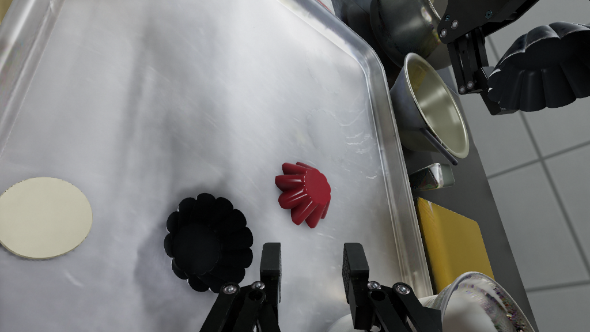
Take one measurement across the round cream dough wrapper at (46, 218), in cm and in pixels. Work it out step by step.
Physical span ≈ 4.4 cm
Opposite edges: (46, 177), (46, 258)
Apparent span = 258 − 177 = 81 px
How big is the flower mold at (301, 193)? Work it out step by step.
Physical span ≈ 5.6 cm
Opposite edges: (294, 222), (308, 165)
Apparent span = √((308 − 294)² + (222 − 165)²) = 59 px
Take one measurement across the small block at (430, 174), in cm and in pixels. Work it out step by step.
Physical span ≈ 3.3 cm
Opposite edges: (429, 165), (433, 189)
Apparent span = √((433 − 429)² + (189 − 165)²) = 24 px
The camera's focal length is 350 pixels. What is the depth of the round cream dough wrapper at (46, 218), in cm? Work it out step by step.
Depth = focal length × physical span ÷ apparent span = 350 × 4.4 ÷ 81 = 19.0 cm
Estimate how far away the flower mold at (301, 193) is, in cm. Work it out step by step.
Depth = focal length × physical span ÷ apparent span = 350 × 5.6 ÷ 59 = 33.2 cm
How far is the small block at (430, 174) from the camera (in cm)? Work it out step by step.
Depth = focal length × physical span ÷ apparent span = 350 × 3.3 ÷ 24 = 48.1 cm
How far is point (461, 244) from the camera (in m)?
0.519
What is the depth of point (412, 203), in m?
0.432
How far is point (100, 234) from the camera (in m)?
0.202
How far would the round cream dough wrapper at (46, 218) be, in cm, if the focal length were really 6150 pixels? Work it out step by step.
Depth = focal length × physical span ÷ apparent span = 6150 × 4.4 ÷ 81 = 334.1 cm
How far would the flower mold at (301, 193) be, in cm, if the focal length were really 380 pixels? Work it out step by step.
Depth = focal length × physical span ÷ apparent span = 380 × 5.6 ÷ 59 = 36.1 cm
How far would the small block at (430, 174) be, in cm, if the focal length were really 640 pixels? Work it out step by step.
Depth = focal length × physical span ÷ apparent span = 640 × 3.3 ÷ 24 = 88.0 cm
